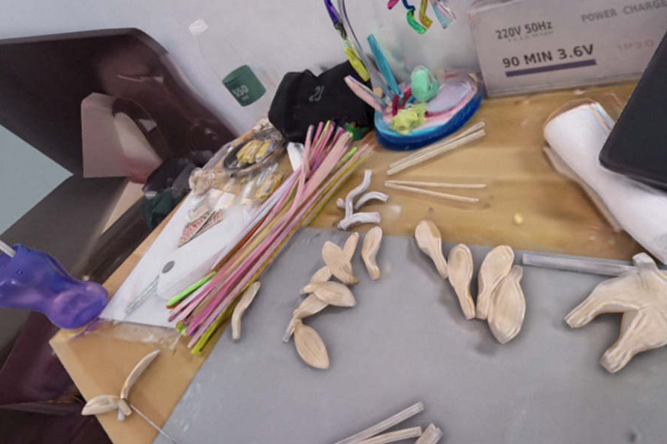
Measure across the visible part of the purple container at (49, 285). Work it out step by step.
Real size: about 7.6 cm
Edges: (41, 312), (58, 261)
Apparent size = sqrt((58 - 41)^2 + (312 - 261)^2) = 54 px
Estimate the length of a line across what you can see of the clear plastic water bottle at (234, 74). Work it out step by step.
Real size: about 6.4 cm
Edges: (223, 84), (247, 64)
Apparent size = sqrt((247 - 223)^2 + (84 - 64)^2) = 31 px
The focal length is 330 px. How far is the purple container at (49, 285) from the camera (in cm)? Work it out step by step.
Depth = focal length * real size / apparent size = 330 * 7.6 / 54 = 46.4 cm
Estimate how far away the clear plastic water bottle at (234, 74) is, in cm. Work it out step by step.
Depth = focal length * real size / apparent size = 330 * 6.4 / 31 = 68.1 cm
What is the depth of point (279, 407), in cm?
29.0
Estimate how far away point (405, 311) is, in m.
0.30
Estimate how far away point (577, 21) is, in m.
0.36
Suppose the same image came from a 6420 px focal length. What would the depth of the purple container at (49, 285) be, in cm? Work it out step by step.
Depth = focal length * real size / apparent size = 6420 * 7.6 / 54 = 903.6 cm
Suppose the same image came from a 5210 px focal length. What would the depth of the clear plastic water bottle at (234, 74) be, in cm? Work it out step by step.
Depth = focal length * real size / apparent size = 5210 * 6.4 / 31 = 1075.6 cm
